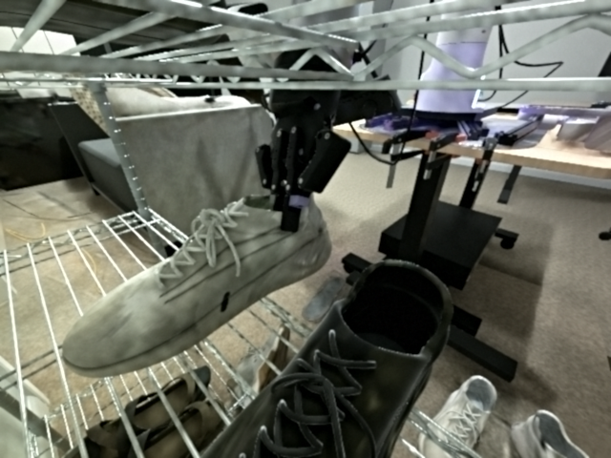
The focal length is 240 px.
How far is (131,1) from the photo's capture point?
6.1 cm

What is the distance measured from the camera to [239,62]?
1528 millimetres

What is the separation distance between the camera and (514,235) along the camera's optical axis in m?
1.38

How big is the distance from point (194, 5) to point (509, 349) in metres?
1.25

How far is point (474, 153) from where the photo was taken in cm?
53.2

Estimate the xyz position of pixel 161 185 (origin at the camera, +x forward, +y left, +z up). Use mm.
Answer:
(1139, 684, 207)

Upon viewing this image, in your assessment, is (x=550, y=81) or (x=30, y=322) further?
(x=30, y=322)

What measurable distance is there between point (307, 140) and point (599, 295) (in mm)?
1682

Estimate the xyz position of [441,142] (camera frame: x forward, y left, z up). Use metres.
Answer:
(0.518, -0.294, 0.187)

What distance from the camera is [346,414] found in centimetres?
13.9

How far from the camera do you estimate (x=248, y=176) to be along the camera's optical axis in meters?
1.52

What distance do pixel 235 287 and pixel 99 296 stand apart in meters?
1.27

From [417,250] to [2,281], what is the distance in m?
1.80

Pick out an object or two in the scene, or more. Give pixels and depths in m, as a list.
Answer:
- black sneaker [366, 385]: 0.146 m
- wire rack [162, 10]: 0.067 m
- white sneaker [118, 328]: 0.201 m
- dark insole [320, 304]: 1.067 m

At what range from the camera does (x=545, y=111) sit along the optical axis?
0.51m

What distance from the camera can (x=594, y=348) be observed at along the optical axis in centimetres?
89.4

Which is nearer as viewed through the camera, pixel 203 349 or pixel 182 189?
pixel 203 349

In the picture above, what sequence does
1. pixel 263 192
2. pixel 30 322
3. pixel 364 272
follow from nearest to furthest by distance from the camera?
1. pixel 364 272
2. pixel 30 322
3. pixel 263 192
